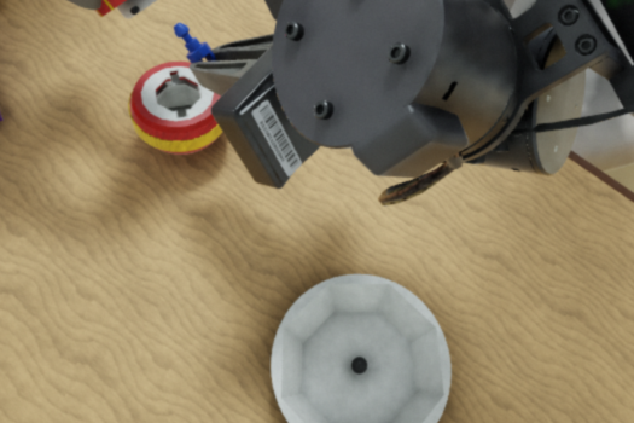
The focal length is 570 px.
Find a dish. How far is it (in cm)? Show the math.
Pixel: (400, 407)
Edge pixels: (270, 369), (451, 369)
Span in the image = 451 − 270 = 181 px
Real span ≈ 10.3 cm
Distance from the camera = focal length × real span ÷ span in the image = 570 × 10.3 ÷ 181 = 32.4 cm
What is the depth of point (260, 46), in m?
0.305
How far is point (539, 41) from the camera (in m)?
0.196
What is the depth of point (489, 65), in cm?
15.9
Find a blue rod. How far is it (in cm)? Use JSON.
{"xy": [199, 51], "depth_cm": 31.9}
